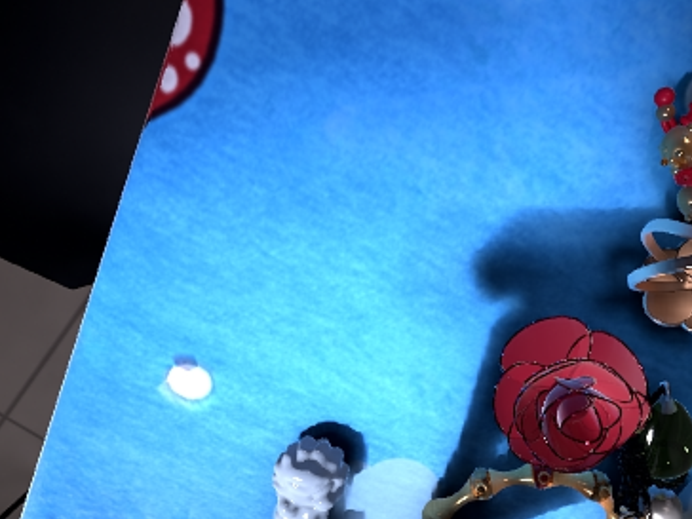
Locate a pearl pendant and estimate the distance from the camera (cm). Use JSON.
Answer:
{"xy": [662, 514], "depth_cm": 12.3}

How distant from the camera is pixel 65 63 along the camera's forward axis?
543 mm

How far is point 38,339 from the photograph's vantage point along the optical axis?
0.96 meters

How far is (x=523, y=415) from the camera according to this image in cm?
12.5

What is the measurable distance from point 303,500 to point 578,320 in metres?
0.10

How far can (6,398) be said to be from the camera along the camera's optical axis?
1.02 metres

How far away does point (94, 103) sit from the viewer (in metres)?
0.55

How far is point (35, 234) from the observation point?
0.61 meters

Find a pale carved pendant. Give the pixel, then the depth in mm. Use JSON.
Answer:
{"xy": [322, 480], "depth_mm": 142}

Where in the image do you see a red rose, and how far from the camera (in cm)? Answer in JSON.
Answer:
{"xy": [578, 390], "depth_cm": 11.0}

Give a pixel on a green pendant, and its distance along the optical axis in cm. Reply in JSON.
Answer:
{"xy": [679, 443], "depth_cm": 11.7}

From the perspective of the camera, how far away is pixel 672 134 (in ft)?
0.32

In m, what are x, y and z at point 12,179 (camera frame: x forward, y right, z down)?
(0.596, -0.342, -0.082)

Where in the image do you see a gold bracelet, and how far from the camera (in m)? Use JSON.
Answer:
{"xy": [599, 487], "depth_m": 0.129}

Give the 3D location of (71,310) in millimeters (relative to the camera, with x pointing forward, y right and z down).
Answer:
(932, -457, 97)

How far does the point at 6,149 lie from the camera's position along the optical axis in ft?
1.92

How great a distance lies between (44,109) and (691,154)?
0.61 metres
